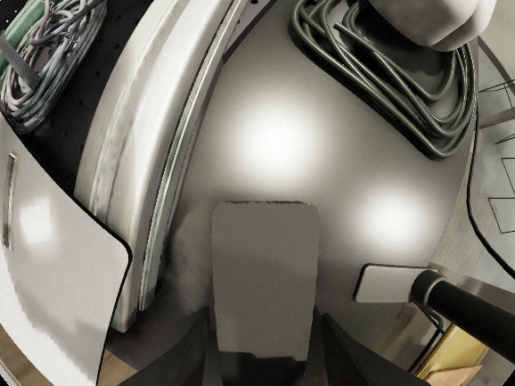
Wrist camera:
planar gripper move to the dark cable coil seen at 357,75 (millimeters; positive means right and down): [61, -150]
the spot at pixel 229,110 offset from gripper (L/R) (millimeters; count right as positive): -21
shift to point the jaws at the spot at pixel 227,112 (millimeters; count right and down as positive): [-23, -124]
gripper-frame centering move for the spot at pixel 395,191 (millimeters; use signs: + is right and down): [89, -75]
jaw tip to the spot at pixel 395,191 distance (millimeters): 119
